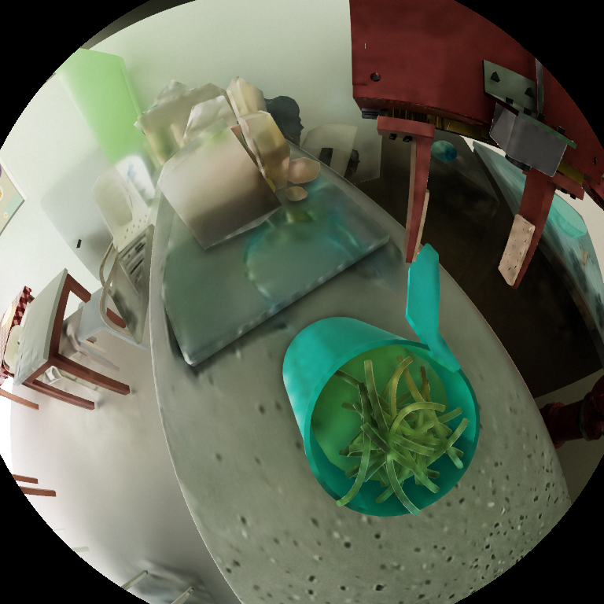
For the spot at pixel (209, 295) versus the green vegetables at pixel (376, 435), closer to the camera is the green vegetables at pixel (376, 435).
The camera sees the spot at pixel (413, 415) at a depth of 143 millimeters.
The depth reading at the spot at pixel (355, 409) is 164 millimeters.
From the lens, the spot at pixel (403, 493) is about 109 millimeters away.
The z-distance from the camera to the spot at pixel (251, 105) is 451 millimeters.
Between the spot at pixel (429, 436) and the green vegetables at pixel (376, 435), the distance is 41 millimeters.
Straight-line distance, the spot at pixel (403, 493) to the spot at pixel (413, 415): 59 millimeters.
